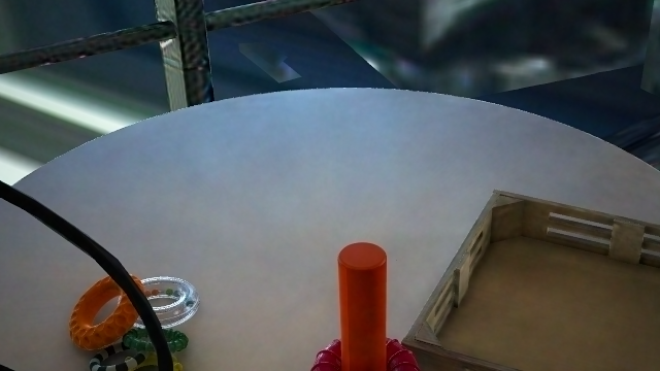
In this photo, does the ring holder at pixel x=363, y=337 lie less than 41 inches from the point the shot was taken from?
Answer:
yes
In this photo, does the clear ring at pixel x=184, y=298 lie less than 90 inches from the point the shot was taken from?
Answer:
yes
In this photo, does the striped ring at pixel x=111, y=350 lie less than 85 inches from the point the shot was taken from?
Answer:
yes
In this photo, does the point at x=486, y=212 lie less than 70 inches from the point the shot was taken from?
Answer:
yes
